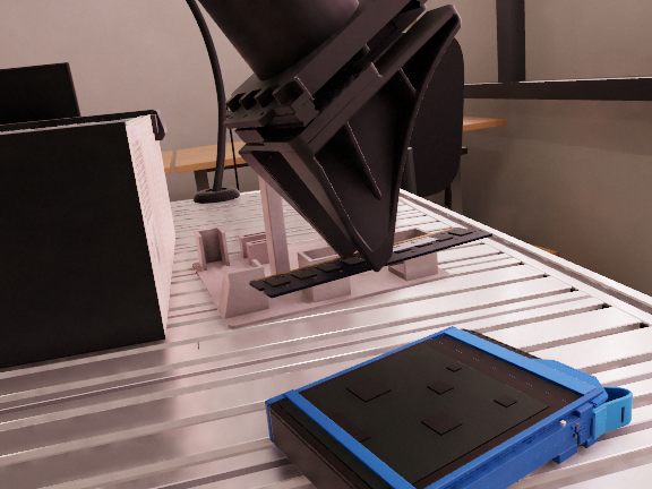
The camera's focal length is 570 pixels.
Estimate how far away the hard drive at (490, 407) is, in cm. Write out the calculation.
True span ~ 18.9 cm
Edge pixels: (265, 407), (632, 407)
Span in pixels = 632 - 265 = 367 px
Distance from the camera = focal length * true span / span in pixels = 570 * 18.9 / 367 = 29.4 cm
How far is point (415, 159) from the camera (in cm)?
195.0
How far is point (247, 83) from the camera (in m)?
0.280
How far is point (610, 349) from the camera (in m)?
0.383
